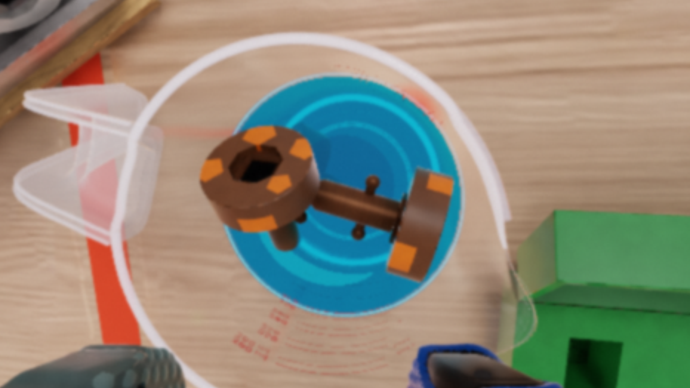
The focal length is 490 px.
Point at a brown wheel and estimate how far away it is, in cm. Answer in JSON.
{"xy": [277, 185], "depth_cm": 13.2}
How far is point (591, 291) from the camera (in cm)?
15.4
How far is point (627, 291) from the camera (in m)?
0.15
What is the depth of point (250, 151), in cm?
14.5
